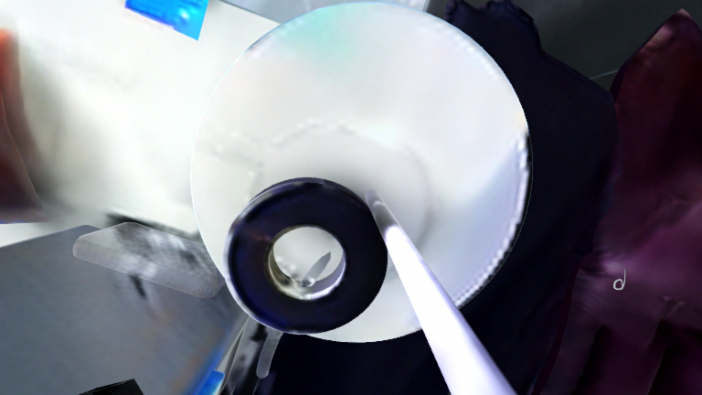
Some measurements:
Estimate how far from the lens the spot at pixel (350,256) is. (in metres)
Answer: That's 0.159 m.
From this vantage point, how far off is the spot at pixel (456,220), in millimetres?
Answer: I'd estimate 179 mm.
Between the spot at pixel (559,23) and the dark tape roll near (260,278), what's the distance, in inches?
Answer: 20.6 in
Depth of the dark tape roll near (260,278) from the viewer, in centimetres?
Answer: Looks like 15.7 cm.
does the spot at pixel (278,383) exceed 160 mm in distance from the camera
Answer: yes
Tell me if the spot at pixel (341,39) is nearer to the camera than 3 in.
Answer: no
